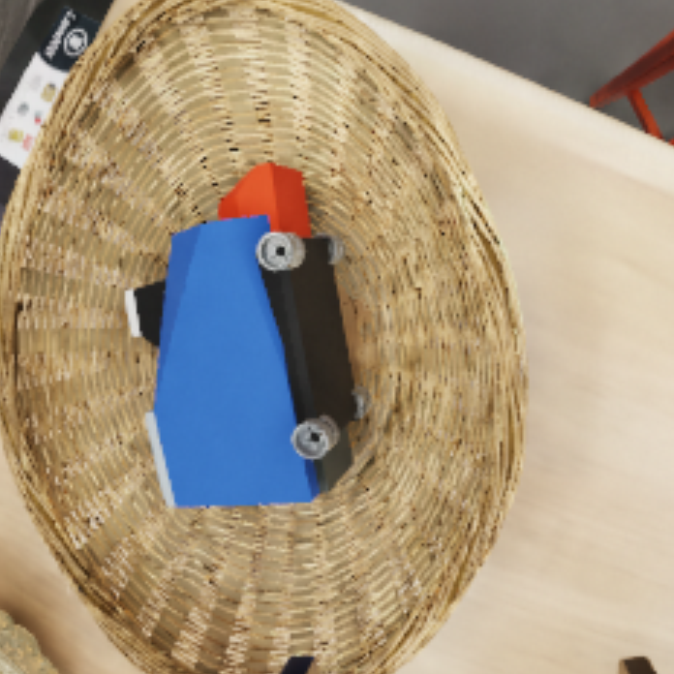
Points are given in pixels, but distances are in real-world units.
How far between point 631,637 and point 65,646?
0.837 feet

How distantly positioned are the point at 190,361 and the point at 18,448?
0.070 m

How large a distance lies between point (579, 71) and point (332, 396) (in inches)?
44.61

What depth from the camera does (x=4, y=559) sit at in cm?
31.5

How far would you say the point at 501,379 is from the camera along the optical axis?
206mm

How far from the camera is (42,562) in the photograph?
1.019 feet

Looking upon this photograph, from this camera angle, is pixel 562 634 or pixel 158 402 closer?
pixel 158 402

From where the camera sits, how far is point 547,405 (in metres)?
0.260

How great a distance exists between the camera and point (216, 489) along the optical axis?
0.742 feet

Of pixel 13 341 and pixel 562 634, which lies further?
pixel 562 634

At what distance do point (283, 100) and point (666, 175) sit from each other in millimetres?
144

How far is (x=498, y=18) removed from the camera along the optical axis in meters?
1.171

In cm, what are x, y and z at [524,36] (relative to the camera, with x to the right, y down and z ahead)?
(33.0, -53.6, 116.7)

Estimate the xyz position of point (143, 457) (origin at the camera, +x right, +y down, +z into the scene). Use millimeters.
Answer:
(-73, 47, 264)

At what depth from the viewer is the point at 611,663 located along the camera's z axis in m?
0.270

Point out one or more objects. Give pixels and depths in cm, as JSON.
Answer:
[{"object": "toy truck", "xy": [254, 312], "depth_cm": 21.4}, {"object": "brown basket", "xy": [370, 315], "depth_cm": 26.2}]

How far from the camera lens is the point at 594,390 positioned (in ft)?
0.841
